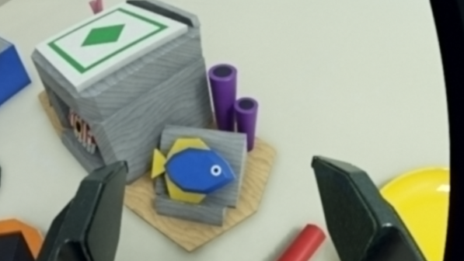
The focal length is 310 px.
Query: Fingertips: closer than 9 in to the reef fish at pixel (195,175)? Reply YES or NO.
Result: YES
Query: Tell me which way, left or right, the TCP should go for the spot at (140,33). Reply in plain English.
Result: Should be left.
Query: What left-right and up-down translation of the end effector aligns it with the tile at pixel (115,28), leaving depth alone in inches? No need to be exact. Reply in plain English.
Result: Just 3 in left and 1 in up.
Query: Left of the end effector or right of it, where's the spot at (406,202)? Reply in plain English.
Result: It's right for the spot at (406,202).
